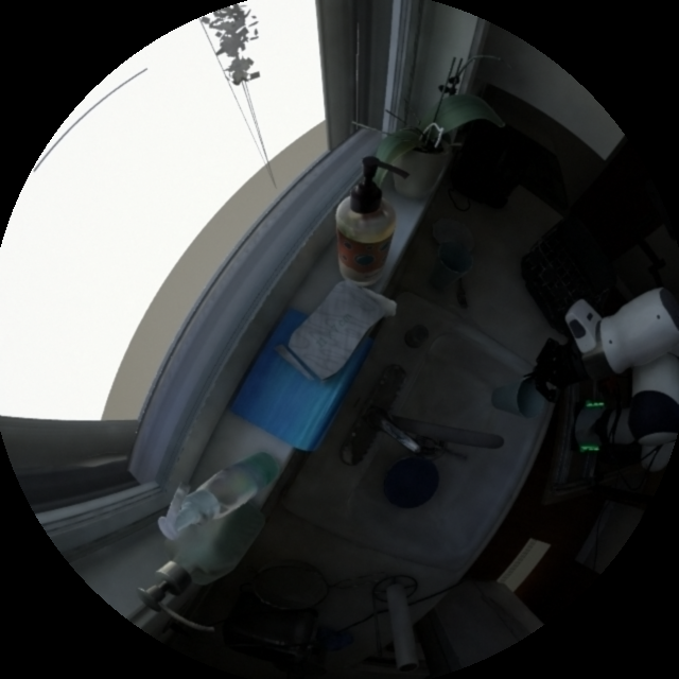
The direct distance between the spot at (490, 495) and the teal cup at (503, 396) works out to thirty-two centimetres.
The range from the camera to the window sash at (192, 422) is twenty-three centimetres.
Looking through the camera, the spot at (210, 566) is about twelve centimetres away.
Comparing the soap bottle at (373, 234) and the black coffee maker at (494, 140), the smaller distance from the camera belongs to the soap bottle.
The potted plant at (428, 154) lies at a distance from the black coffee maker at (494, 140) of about fifty-one centimetres.
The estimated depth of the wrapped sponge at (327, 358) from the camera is twenty-eight centimetres.
